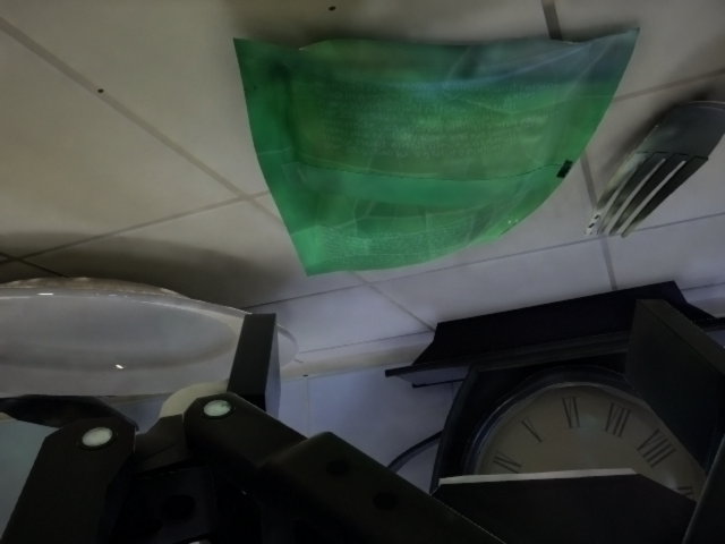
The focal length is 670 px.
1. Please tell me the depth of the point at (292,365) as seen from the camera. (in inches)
19.7 inches
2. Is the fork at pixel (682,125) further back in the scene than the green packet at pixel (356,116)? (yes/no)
Yes
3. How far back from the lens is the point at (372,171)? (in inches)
6.6 inches
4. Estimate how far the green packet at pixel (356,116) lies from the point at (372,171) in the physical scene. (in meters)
0.015 meters
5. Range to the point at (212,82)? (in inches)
6.8 inches
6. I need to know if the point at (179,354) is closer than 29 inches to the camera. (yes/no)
Yes
